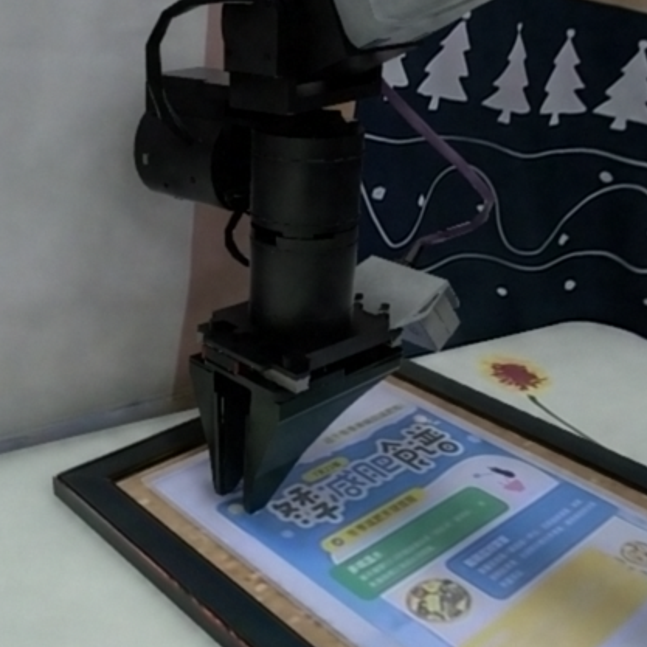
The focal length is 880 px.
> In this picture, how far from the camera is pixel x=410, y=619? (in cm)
43.4 centimeters
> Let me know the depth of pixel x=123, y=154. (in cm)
52.6 centimeters
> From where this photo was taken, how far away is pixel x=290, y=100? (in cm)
39.9 centimeters
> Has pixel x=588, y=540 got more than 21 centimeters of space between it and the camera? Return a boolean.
true
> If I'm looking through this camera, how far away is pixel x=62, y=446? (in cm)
57.3 centimeters
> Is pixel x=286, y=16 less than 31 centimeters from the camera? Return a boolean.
false
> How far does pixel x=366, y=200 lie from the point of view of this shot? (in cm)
63.3 centimeters
